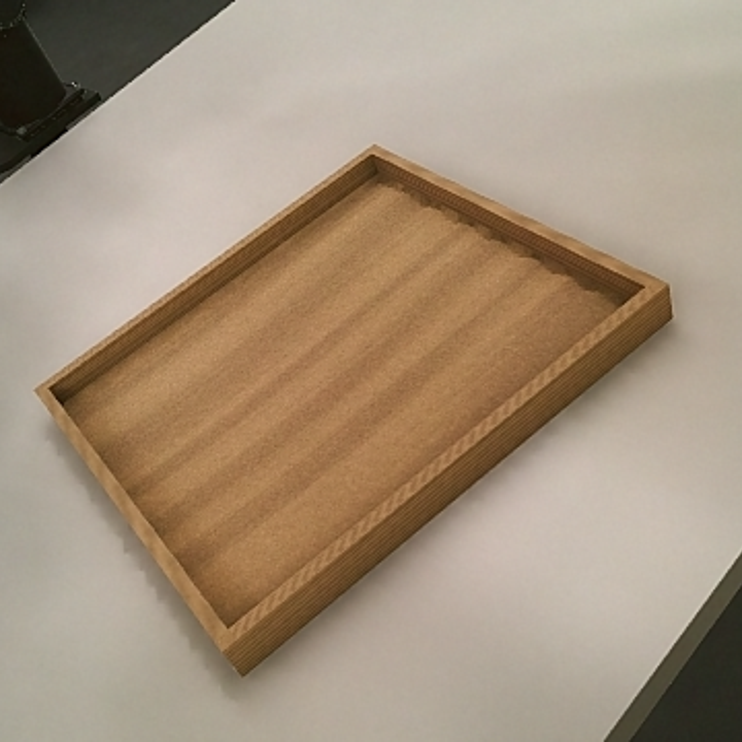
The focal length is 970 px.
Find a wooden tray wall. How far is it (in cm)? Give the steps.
Location: (481, 444)
Edge pixels: (228, 659), (669, 291)
Size in the image = √((669 - 228)² + (659 - 291)²) = 574 px
Real size ≈ 28.9 cm
Distance from the camera = focal length × real size / size in the image = 970 × 28.9 / 574 = 48.8 cm
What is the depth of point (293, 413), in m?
0.556
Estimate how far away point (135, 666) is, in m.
0.484
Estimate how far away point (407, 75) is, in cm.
78.7
